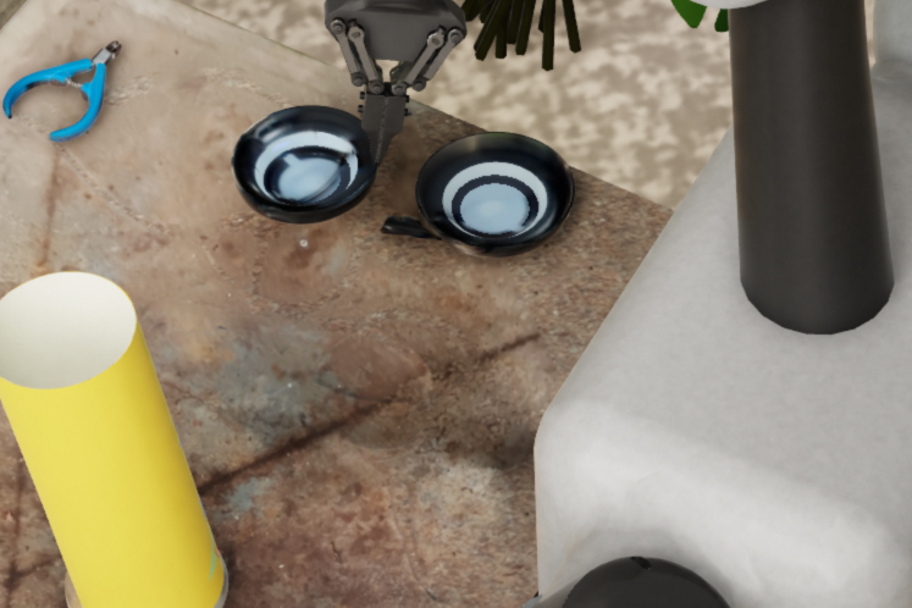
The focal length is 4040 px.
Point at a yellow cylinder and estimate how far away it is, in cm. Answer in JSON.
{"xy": [108, 420], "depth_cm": 231.6}
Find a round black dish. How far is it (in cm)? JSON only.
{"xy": [316, 152], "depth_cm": 271.7}
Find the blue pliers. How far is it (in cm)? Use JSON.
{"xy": [95, 98], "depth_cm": 278.7}
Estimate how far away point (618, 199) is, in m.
2.719
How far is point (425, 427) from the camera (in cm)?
259.1
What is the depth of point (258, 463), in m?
2.578
